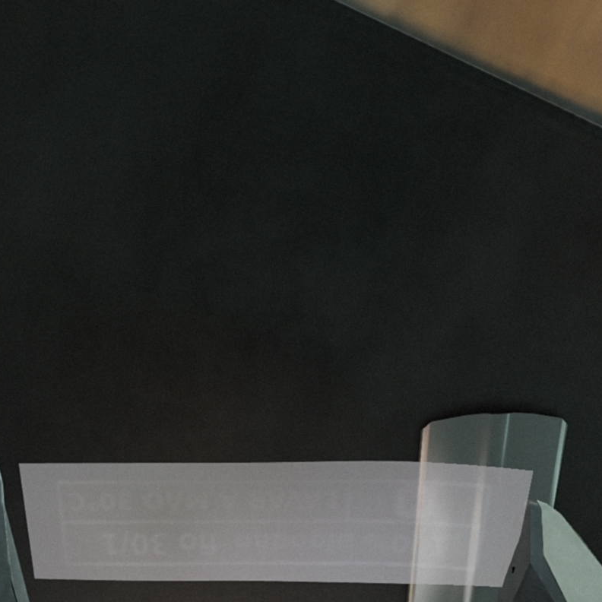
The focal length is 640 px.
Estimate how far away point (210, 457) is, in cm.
17.7
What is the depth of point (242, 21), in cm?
13.9
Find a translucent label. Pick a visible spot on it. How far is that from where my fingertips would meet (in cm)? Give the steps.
Where the fingertips would meet: at (266, 489), depth ≈ 11.8 cm
Translucent label: at (364, 524), depth ≈ 10.9 cm
Forward = object depth − fingertip depth = 10.9 − 11.8 = -0.9 cm
Right of the fingertips ≈ 1.6 cm
Down from the fingertips ≈ 0.4 cm
Straight-line distance = √(forward² + right² + down²) = √((-0.9)² + 1.6² + 0.4²) = 1.9 cm
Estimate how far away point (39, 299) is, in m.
0.162
